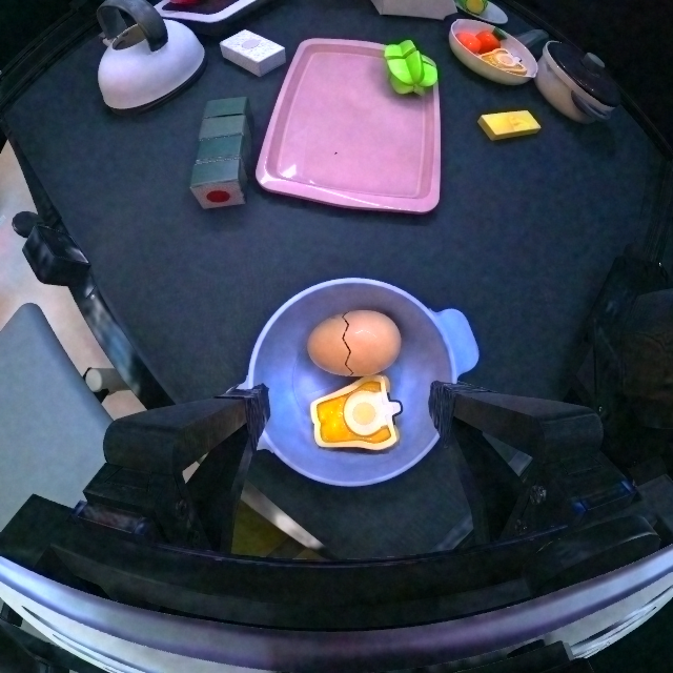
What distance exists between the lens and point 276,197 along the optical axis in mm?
245

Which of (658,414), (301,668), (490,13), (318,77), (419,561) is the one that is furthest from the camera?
(490,13)

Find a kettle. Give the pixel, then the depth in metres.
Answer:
[148,59], 0.196 metres

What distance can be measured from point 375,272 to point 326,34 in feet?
1.020

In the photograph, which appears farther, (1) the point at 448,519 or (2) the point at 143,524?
(1) the point at 448,519

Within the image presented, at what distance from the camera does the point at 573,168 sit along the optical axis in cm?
27.1

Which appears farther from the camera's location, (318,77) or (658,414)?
(318,77)

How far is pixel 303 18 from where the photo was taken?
0.273m

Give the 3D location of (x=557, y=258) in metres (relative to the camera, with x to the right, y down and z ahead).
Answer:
(0.210, -0.074, 0.256)

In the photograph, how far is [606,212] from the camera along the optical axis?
0.269 meters

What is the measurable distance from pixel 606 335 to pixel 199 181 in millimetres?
349

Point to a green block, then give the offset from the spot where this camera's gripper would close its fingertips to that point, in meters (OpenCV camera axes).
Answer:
(210, 149), offset (-0.100, -0.164, 0.067)

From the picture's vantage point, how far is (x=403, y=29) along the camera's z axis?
0.279m

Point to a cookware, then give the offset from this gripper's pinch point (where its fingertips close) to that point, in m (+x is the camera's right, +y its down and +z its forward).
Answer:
[585,76], offset (0.280, -0.322, 0.072)

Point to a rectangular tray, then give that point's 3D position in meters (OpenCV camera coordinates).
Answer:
(374, 162), at (0.032, -0.147, 0.251)

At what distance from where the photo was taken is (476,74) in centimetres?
27.6

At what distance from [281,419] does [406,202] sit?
185 mm

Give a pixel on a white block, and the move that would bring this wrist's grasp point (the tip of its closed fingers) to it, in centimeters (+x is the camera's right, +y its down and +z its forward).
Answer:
(251, 46), offset (-9.3, -32.3, 9.8)

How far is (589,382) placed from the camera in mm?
215

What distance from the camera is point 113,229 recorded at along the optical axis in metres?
0.235

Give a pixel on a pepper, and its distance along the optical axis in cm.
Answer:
[361,411], 20.7 cm

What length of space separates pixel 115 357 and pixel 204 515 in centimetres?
20.5

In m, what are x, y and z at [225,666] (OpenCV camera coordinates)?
(-0.009, 0.027, 0.016)
